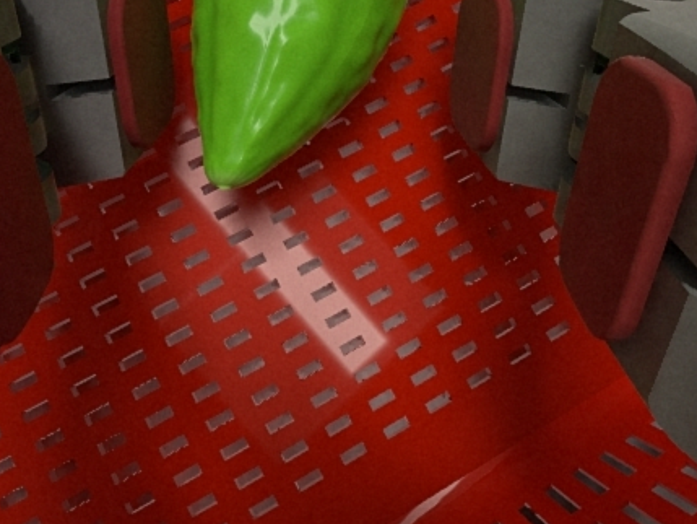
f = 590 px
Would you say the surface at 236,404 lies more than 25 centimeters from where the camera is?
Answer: no
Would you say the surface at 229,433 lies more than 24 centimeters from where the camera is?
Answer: no
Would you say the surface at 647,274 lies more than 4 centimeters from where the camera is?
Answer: yes
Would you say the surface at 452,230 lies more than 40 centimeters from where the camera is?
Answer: no
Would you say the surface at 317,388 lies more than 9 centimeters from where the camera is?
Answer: yes
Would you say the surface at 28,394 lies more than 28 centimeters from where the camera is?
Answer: no
